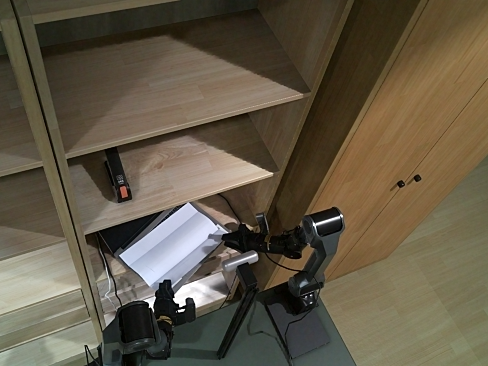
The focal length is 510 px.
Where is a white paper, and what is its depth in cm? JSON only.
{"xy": [193, 238], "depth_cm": 165.8}
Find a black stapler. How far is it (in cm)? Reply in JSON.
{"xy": [121, 187], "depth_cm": 131.2}
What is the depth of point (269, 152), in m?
1.505
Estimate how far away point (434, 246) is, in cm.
275.7
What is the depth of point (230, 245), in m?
1.641
